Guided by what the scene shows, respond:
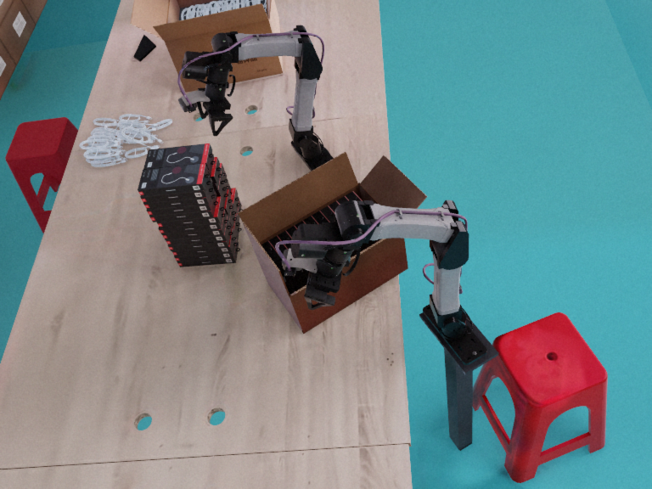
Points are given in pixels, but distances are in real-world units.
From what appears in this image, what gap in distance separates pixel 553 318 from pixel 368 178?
73.6cm

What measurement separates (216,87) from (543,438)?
143.2 cm

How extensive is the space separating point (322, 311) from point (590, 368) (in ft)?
2.644

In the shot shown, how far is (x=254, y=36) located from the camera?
6.146 feet

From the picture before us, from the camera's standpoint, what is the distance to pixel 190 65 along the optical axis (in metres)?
1.864

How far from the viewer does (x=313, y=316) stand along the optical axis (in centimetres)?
186.9

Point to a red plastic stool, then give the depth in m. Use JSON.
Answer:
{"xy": [534, 364], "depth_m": 2.026}

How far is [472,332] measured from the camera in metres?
1.764

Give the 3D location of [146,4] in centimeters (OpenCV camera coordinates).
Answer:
(-66.5, -88.9, 253.7)

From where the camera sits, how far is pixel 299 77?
6.485ft

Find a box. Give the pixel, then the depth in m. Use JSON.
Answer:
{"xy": [169, 177], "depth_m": 1.851}

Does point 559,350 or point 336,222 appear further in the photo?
point 559,350

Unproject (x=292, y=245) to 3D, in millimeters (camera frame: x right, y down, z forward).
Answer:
(-68, 3, 1398)

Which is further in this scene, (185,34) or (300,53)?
(185,34)

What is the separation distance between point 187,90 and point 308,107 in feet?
2.520

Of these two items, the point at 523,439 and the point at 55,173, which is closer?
the point at 523,439

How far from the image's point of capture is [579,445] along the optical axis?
2215 mm

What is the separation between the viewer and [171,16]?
2.605 metres

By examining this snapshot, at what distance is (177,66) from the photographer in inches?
100.58
